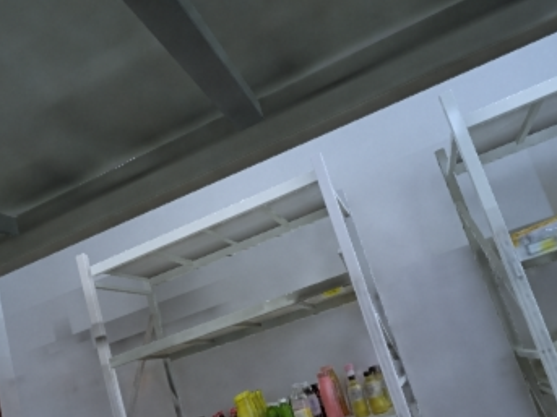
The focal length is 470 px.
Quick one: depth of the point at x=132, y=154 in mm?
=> 462mm
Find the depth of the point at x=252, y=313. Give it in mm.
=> 1782mm
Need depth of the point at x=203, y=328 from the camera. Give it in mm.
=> 1829mm
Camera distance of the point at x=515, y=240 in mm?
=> 1616mm
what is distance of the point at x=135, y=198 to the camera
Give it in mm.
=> 452mm
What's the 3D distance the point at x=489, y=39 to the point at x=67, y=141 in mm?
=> 351mm
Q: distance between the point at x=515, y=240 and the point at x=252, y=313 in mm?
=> 967mm
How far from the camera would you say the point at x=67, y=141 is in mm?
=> 413mm
